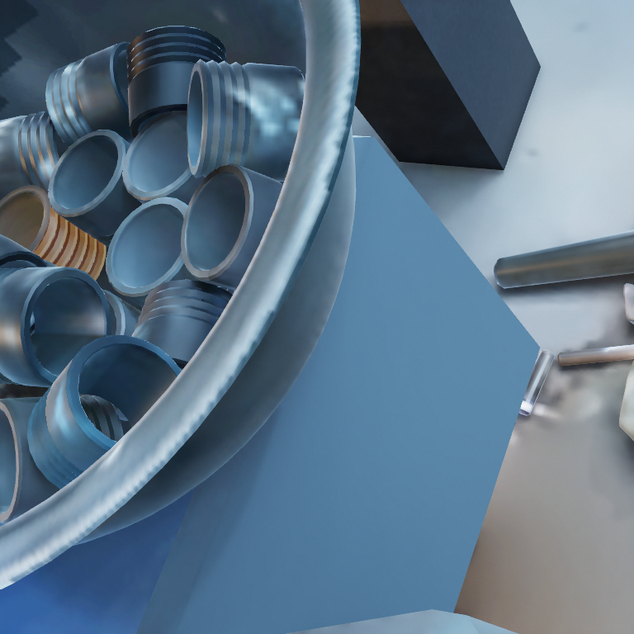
Of the pair the point at (255, 368) and the point at (448, 391), the one farther out is the point at (448, 391).
In camera coordinates, the point at (195, 381) has a depth of 15 centimeters.
The camera is separated from the point at (254, 556) by 24 centimeters.
The camera's distance to the point at (53, 120) comes out to 26 centimeters.
